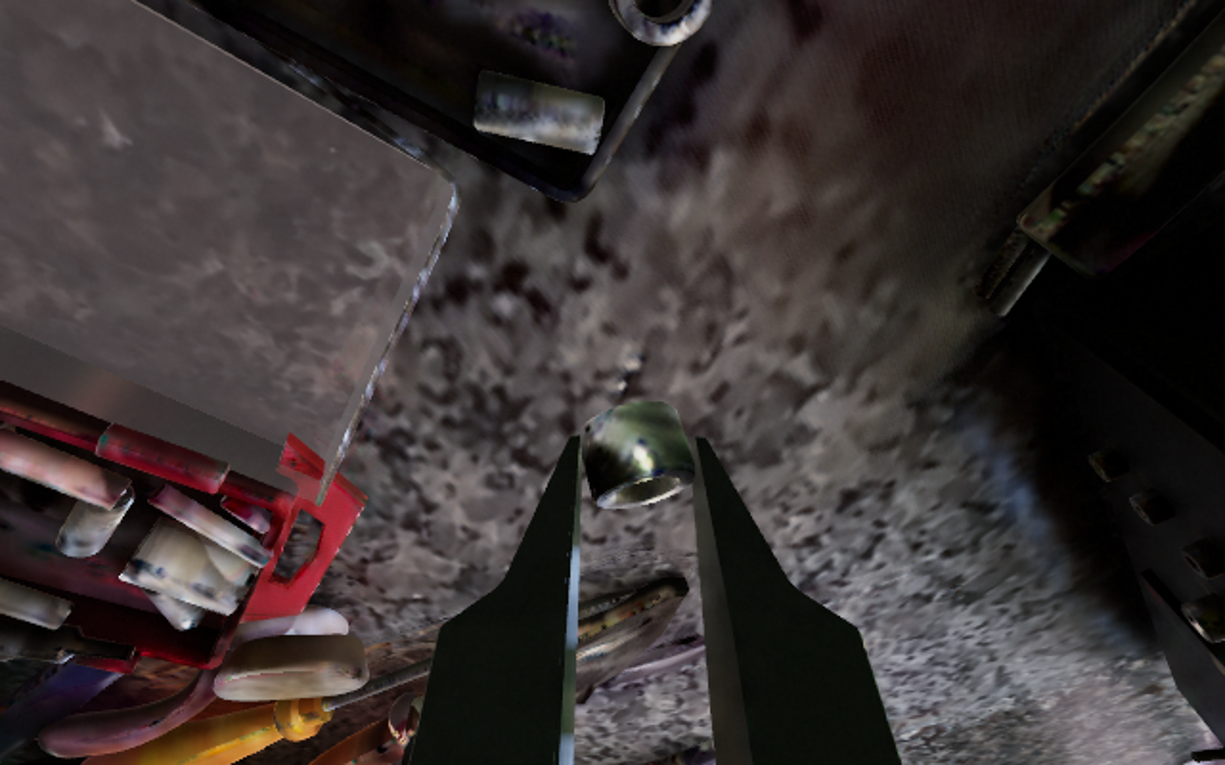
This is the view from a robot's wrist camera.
I need the width of the loose socket at pixel (623, 446). In mm, please. Just the number. 15
Along the viewing direction, how far away is the loose socket at pixel (623, 446)? In mm, please. Just the number. 84
